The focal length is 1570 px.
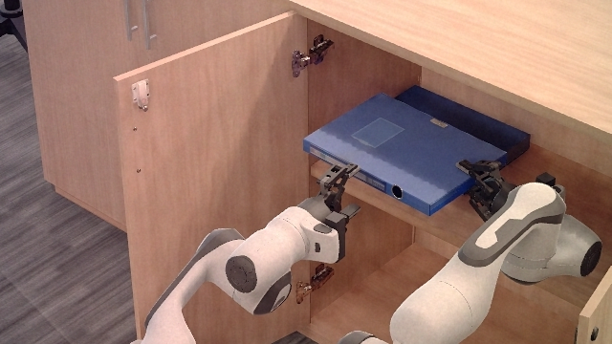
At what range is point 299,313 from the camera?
355.5 cm

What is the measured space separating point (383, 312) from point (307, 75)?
2.242 feet

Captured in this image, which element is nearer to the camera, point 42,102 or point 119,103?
point 119,103

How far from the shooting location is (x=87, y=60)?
3710mm

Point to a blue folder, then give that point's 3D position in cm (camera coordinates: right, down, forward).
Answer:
(392, 150), at (16.6, -4.1, 300.2)

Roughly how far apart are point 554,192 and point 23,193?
1849 mm

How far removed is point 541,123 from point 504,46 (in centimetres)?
46.7

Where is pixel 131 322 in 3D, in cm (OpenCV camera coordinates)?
(-40.9, 35.3, 368.0)

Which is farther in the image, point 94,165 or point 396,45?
point 94,165

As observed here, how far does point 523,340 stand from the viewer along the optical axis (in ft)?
11.596

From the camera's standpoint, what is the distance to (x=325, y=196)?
284.8 centimetres

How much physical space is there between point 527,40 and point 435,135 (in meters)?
0.255

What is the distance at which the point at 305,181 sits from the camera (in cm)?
336.1

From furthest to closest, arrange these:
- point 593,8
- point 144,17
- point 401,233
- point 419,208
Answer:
point 401,233, point 144,17, point 593,8, point 419,208

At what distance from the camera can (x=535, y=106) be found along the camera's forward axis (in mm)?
2795

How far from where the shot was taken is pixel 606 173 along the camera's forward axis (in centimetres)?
331.8

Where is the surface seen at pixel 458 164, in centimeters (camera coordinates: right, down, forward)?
(28.7, -1.3, 295.0)

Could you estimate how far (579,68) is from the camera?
288.5cm
